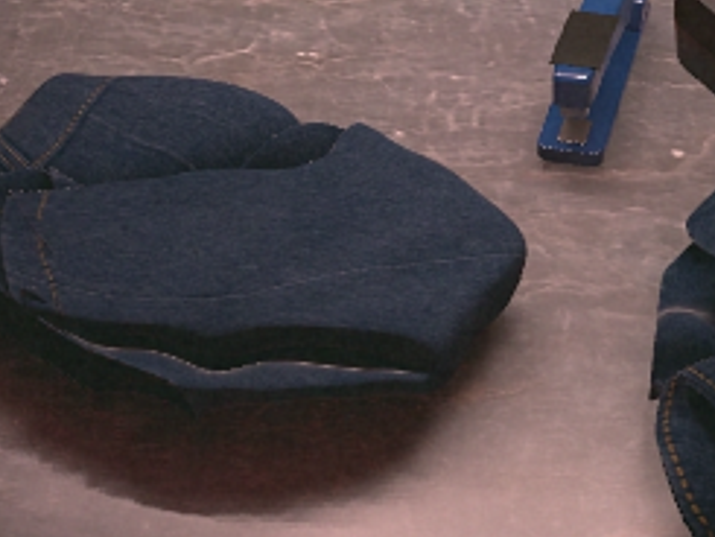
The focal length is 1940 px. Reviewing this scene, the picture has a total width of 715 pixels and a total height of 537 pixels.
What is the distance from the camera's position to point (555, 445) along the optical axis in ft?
2.91

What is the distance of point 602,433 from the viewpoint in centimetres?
89.1

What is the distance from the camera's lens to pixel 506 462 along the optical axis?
2.892ft

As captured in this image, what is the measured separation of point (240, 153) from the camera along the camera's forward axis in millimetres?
998

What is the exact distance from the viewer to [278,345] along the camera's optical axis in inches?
35.61

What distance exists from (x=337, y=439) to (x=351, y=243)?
97 millimetres

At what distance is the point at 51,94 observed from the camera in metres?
1.03

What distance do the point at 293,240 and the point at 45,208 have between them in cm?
12.5

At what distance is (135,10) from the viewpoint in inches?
46.09

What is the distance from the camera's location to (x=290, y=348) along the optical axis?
3.055ft

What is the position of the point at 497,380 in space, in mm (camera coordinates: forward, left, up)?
(920, -67, -53)

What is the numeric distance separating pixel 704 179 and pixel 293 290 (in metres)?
0.25

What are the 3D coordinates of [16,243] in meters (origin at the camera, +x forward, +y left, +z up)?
(0.940, 0.164, 0.012)

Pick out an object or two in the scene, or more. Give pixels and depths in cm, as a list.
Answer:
- dark blue denim garment (234, 293): 91.1 cm
- blue stapler (590, 91): 100.9 cm
